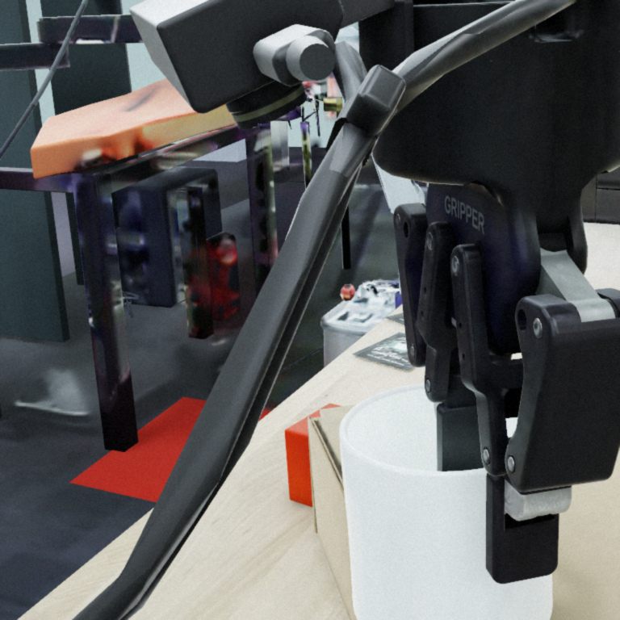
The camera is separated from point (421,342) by 14 inches.
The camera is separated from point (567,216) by 10 inches.
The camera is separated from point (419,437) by 16 inches.
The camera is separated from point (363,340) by 38 inches.
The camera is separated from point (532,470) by 10 inches.
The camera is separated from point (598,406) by 10 inches.
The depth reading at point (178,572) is 23 inches.
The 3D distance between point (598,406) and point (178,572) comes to 15 inches.
